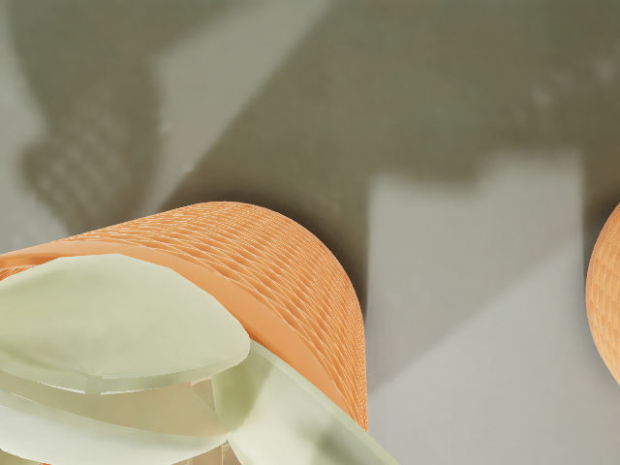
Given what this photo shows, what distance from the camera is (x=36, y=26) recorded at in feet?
0.67

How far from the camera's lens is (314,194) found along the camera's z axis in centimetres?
20.3

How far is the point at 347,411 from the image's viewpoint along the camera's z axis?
11.2cm

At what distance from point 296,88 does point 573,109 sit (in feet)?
0.25

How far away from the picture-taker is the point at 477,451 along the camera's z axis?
0.21 m

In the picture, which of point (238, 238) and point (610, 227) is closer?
point (238, 238)

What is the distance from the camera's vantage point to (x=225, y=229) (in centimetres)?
15.1

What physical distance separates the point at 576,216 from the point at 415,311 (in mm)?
52

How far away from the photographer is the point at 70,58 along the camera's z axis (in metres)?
0.20

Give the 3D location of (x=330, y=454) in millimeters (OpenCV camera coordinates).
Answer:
(2, 23, 74)

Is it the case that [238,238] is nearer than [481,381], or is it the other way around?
[238,238]

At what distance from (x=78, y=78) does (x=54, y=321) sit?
0.525 ft

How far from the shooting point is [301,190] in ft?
0.67

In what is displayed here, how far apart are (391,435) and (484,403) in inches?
1.16

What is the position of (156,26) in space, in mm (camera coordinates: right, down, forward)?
(-44, -59, 200)

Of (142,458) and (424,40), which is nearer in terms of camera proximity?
(142,458)

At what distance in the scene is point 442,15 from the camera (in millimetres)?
191
